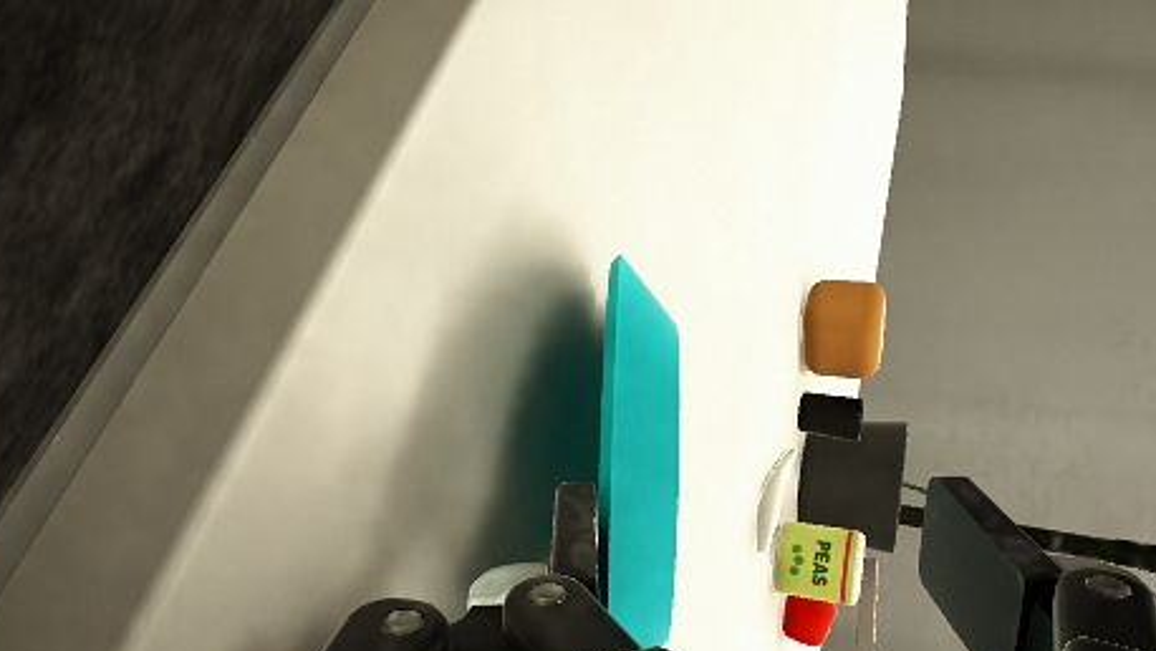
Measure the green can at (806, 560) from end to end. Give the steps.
Real size ~ 5.2 cm
Endpoints: (775, 556), (862, 569)
Size in pixels = sqrt((862 - 775)**2 + (569 - 556)**2) = 88 px
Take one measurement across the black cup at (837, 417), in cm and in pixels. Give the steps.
Real size ~ 4.1 cm
Endpoints: (797, 412), (862, 420)
Size in pixels = sqrt((862 - 797)**2 + (420 - 412)**2) = 65 px
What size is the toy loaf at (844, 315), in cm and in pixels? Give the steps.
Real size ~ 6.3 cm
Endpoints: (844, 280), (844, 377)
Size in pixels = 377 - 280 = 97 px
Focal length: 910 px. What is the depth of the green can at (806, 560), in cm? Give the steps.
Distance from the camera = focal length * real size / size in pixels = 910 * 5.2 / 88 = 53.8 cm
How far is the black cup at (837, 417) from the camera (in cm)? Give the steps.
Distance from the camera = focal length * real size / size in pixels = 910 * 4.1 / 65 = 57.4 cm
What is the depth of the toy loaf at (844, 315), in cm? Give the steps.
Distance from the camera = focal length * real size / size in pixels = 910 * 6.3 / 97 = 59.1 cm
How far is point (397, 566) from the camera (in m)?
0.146
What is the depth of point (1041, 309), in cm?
189.3
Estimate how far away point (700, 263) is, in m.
0.315
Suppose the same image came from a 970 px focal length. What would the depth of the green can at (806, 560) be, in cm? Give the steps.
Distance from the camera = focal length * real size / size in pixels = 970 * 5.2 / 88 = 57.3 cm
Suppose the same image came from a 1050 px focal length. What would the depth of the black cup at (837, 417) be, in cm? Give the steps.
Distance from the camera = focal length * real size / size in pixels = 1050 * 4.1 / 65 = 66.2 cm
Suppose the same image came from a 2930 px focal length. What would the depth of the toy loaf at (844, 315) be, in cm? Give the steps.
Distance from the camera = focal length * real size / size in pixels = 2930 * 6.3 / 97 = 190.3 cm
